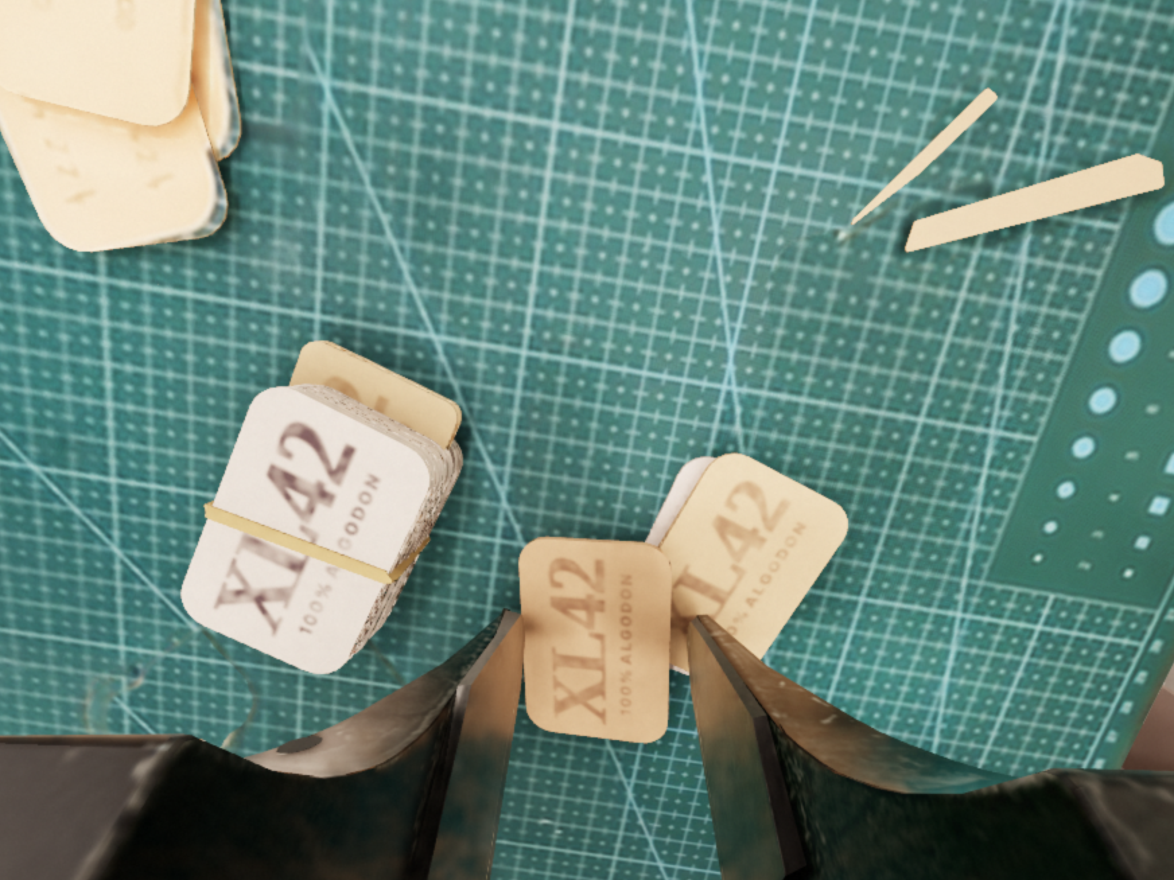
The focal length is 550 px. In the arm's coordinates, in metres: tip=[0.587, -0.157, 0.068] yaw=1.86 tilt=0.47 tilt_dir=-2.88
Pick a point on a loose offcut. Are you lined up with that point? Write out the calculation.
Loose offcut: pixel (995, 211)
Spot straight below the gripper: (602, 601)
Offset right in the picture: about 0.086 m
Offset up in the picture: about 0.094 m
Picture right, in the arm's axes = (cos(yaw), sin(yaw)) = (cos(1.86), sin(1.86)) = (-0.285, 0.958)
Picture up, in the arm's axes = (-sin(yaw), cos(yaw)) = (-0.958, -0.285)
Move = offset right * picture right + offset up * picture up = 0.086 * (-0.285, 0.958) + 0.094 * (-0.958, -0.285) = (-0.115, 0.056) m
Target = tip + move = (0.587, -0.157) + (-0.115, 0.056) = (0.472, -0.101) m
Distance to move = sqrt((-0.115)^2 + 0.056^2) = 0.128 m
Lined up (within 0.02 m)? 0.128 >= 0.02, so no
